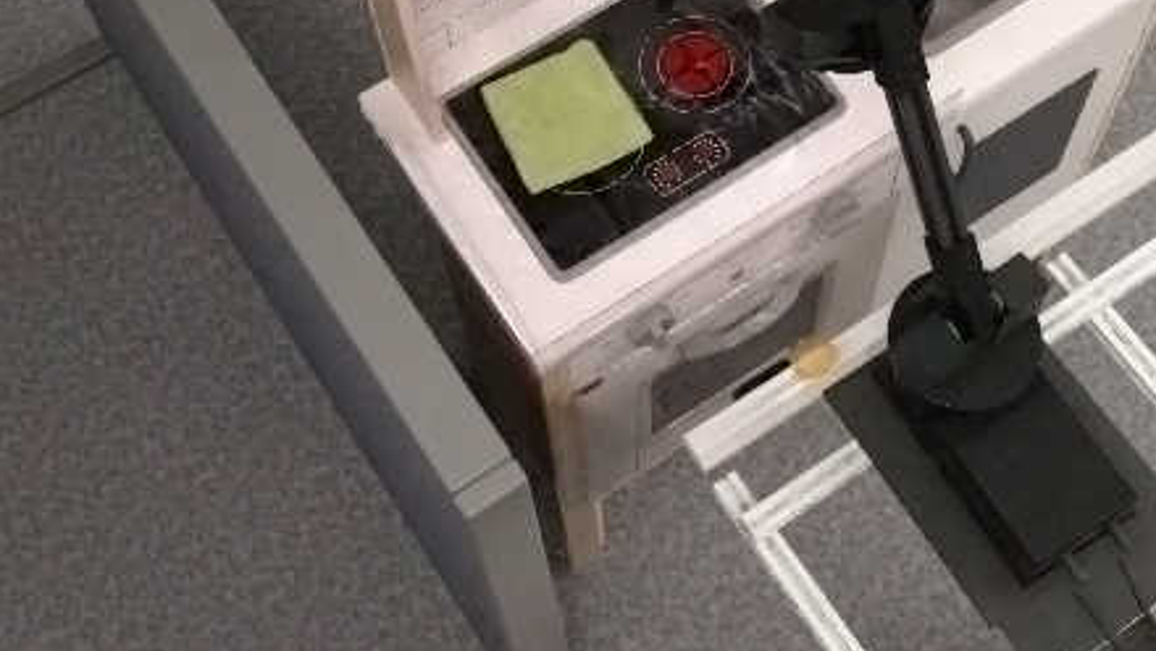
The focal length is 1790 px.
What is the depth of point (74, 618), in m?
1.900
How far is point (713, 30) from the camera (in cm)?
146.9
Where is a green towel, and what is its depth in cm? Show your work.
Position in the image: (550, 106)
Edge pixels: (504, 145), (622, 86)
Size in the image = √((622 - 504)² + (145 - 86)²) = 132 px
True size ≈ 10.7 cm
Distance from the camera = focal length × true size / size in the image = 1790 × 10.7 / 132 = 145.1 cm
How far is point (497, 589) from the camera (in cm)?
118.4
